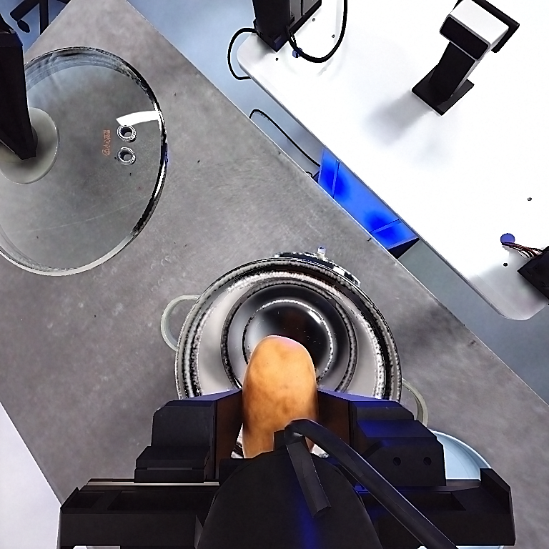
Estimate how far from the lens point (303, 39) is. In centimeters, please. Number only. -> 35.6
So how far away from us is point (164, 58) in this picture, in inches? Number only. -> 15.9
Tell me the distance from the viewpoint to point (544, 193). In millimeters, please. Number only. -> 292
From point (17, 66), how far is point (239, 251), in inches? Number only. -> 10.6
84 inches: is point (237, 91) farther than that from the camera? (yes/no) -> No.
